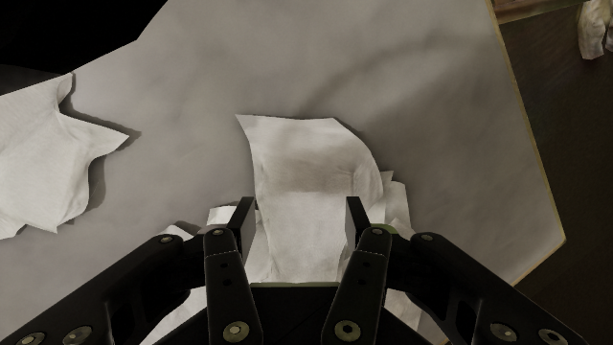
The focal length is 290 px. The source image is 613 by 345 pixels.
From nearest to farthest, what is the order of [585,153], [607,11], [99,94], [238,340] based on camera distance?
1. [238,340]
2. [99,94]
3. [607,11]
4. [585,153]

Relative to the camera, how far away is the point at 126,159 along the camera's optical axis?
21.1cm

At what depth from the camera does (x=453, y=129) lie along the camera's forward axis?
0.28m

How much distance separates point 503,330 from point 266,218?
17.4 centimetres

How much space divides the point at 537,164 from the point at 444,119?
14.8 cm

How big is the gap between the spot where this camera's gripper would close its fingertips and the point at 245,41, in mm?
132

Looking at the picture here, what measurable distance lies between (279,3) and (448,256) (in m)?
0.20

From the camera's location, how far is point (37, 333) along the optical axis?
70mm

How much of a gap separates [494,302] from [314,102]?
0.619 feet

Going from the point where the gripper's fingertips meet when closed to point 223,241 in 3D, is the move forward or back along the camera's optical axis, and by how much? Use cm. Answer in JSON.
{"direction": "back", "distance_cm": 5.6}

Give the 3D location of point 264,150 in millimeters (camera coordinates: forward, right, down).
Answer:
(226, -33, -17)

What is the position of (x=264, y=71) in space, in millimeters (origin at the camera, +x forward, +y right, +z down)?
(219, -32, -77)

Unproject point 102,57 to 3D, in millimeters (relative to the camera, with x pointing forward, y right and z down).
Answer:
(189, -133, -75)

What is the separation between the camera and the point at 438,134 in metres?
0.28

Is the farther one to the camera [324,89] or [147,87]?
[324,89]

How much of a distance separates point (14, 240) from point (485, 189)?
42.1cm

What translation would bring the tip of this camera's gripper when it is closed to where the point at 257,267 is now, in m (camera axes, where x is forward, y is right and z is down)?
(0.057, -0.035, 0.050)

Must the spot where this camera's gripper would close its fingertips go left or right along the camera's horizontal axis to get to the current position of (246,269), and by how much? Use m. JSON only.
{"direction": "left", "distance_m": 0.043}

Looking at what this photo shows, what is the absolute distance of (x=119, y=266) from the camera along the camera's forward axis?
3.77 inches

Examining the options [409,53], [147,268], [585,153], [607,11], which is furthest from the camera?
[585,153]

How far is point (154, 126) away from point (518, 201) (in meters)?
0.39

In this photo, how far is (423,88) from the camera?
26.1 centimetres

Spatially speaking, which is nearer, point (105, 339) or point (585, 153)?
point (105, 339)

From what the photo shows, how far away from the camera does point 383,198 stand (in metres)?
0.27

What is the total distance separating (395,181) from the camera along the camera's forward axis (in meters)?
0.27

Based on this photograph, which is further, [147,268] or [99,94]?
[99,94]

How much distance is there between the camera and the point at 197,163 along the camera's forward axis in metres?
0.23
